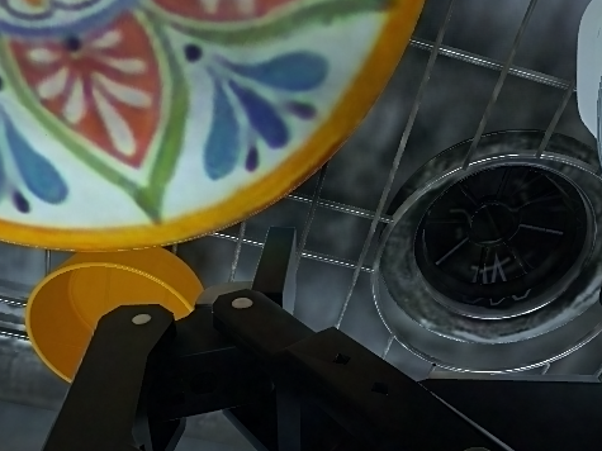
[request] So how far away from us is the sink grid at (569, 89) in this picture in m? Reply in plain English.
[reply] Maybe 0.212 m.
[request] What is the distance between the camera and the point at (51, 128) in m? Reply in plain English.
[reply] The depth is 0.223 m.
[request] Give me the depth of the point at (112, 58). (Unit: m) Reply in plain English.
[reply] Estimated at 0.208 m.
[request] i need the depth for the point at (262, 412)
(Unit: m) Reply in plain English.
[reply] Approximately 0.119 m.
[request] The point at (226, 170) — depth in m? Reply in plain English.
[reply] It's roughly 0.218 m from the lens.
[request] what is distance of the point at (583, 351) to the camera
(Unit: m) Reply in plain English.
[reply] It's roughly 0.308 m from the lens.
